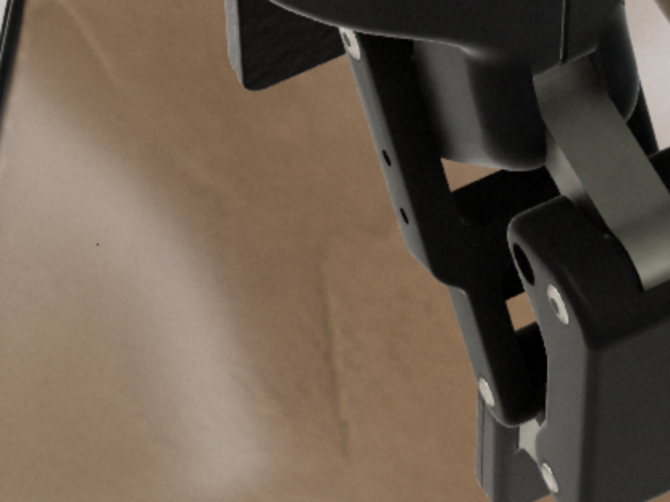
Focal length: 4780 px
Please estimate how far the spot at column 389, row 313 lies from the spot at column 323, row 472. Use cm. Answer in a sentence.

The distance is about 4.2 cm.

Identify the one closer to the camera: the spot at column 323, row 472 or the spot at column 435, row 26. Answer in a sentence.

The spot at column 435, row 26 is closest.

distance from camera to the spot at column 267, row 309, in cm? Answer in a sentence.

The spot at column 267, row 309 sits about 93.9 cm away.

